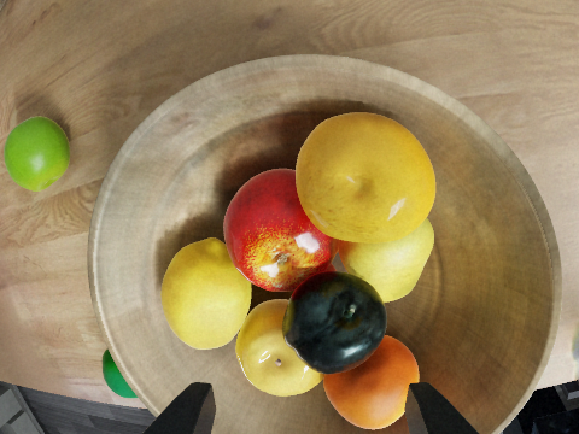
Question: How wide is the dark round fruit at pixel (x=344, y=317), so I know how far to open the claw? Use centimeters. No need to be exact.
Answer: approximately 6cm

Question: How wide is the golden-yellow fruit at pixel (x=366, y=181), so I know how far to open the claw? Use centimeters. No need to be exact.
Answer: approximately 7cm

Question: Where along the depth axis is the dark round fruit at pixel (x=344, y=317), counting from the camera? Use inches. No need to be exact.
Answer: approximately 8in

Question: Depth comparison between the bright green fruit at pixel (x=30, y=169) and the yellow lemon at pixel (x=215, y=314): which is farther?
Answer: the bright green fruit

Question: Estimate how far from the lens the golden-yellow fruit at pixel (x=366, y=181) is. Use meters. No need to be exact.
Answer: approximately 0.18m

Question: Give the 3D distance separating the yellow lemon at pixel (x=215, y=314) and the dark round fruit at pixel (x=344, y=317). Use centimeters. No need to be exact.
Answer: approximately 9cm

